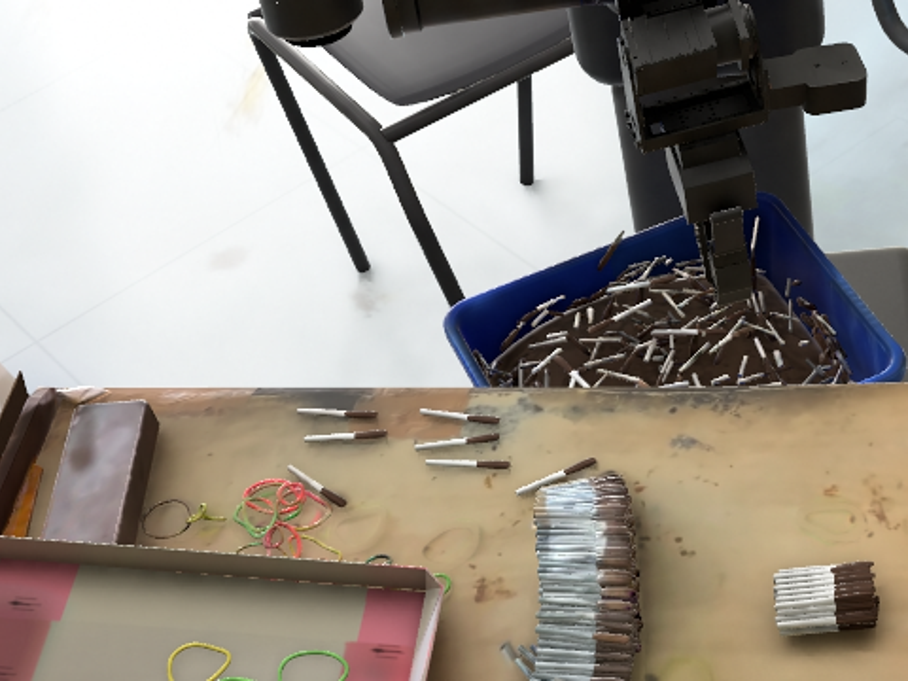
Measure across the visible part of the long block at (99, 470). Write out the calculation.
Physical span ~ 6.9 cm
Endpoints: (60, 462), (148, 481)
Span in the image = sqrt((148 - 60)**2 + (481 - 462)**2) = 90 px
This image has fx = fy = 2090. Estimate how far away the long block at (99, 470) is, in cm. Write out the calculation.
Distance from the camera = focal length * physical span / span in the image = 2090 * 6.9 / 90 = 160.2 cm
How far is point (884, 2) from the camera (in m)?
2.59
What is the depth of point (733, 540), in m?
1.51
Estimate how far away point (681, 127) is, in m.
1.52
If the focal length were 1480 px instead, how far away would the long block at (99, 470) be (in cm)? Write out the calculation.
Distance from the camera = focal length * physical span / span in the image = 1480 * 6.9 / 90 = 113.5 cm
